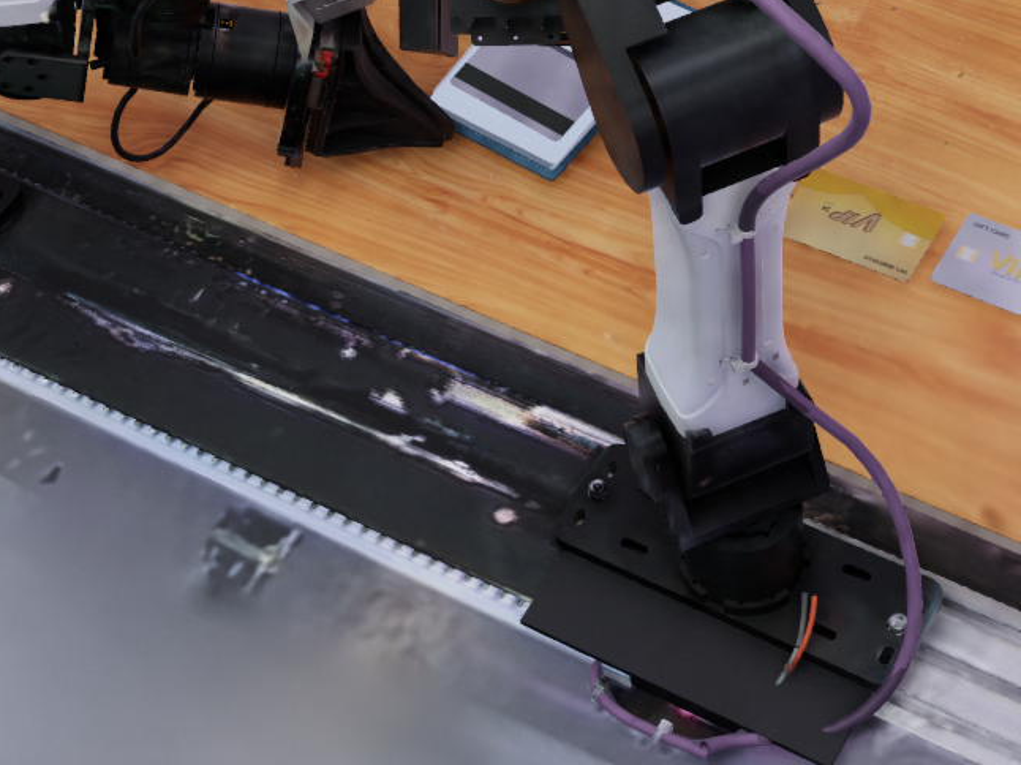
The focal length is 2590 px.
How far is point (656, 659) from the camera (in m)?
1.34
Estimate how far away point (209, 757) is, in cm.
134.7
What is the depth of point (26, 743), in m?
1.37
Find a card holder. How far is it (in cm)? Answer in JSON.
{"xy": [519, 152], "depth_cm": 155.7}
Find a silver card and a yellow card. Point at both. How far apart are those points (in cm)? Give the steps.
Silver card: at (966, 264), depth ≈ 146.9 cm
Yellow card: at (827, 201), depth ≈ 150.9 cm
Offset across the image ≈ 8.2 cm
Depth offset = 150.9 - 146.9 = 4.0 cm
Distance = √(offset across the image² + depth offset²) = √(8.2² + 4.0²) = 9.1 cm
